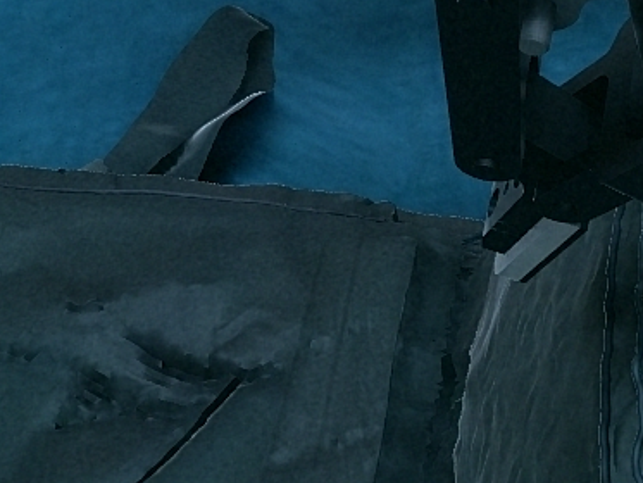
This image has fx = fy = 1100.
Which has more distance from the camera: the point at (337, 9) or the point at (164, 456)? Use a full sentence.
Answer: Out of the point at (164, 456) and the point at (337, 9), the one further from the camera is the point at (337, 9).
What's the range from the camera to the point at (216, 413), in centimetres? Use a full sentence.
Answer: The camera sees the point at (216, 413) at a depth of 39.2 centimeters.
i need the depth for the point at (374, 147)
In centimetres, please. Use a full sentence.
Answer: The depth at the point at (374, 147) is 51.1 centimeters.
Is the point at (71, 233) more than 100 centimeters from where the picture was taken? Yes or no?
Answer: no
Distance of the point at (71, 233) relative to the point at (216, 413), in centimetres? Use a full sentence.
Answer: The vector from the point at (216, 413) to the point at (71, 233) has a length of 11.1 centimeters.
